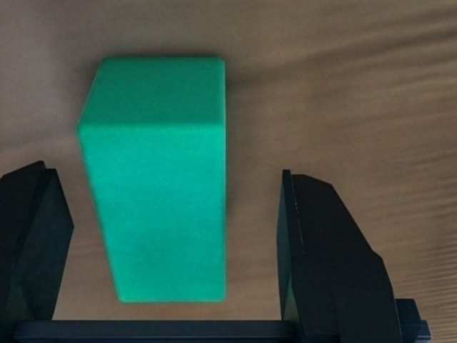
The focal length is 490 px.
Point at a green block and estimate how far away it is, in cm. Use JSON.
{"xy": [149, 145], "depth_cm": 10.0}
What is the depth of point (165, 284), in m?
0.13
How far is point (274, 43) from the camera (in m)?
0.12
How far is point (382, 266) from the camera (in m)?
0.09
